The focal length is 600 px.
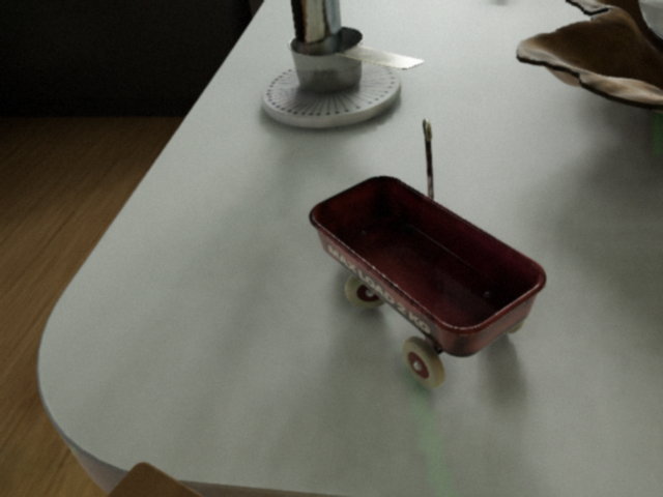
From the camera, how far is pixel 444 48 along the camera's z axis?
1.619ft

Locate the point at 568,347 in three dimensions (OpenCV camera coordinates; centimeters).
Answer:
(9.7, 4.0, 24.4)

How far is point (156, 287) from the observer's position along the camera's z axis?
301 mm

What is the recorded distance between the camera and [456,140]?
37.9cm

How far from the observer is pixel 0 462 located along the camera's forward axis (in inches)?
43.26

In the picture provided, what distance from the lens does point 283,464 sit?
218 millimetres

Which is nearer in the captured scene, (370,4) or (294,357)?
(294,357)

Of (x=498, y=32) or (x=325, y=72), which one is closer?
(x=325, y=72)

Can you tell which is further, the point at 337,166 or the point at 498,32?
the point at 498,32

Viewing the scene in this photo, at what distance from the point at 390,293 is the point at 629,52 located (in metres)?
0.26

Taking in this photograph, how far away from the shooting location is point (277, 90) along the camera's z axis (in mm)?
444

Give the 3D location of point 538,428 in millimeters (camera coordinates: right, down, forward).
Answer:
(75, 65, 218)

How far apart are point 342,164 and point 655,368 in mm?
209

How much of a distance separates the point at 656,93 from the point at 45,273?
4.952 feet

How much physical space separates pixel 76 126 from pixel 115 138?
216 millimetres

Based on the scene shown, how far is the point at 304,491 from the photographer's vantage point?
20.9cm

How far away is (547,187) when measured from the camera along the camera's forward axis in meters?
0.33
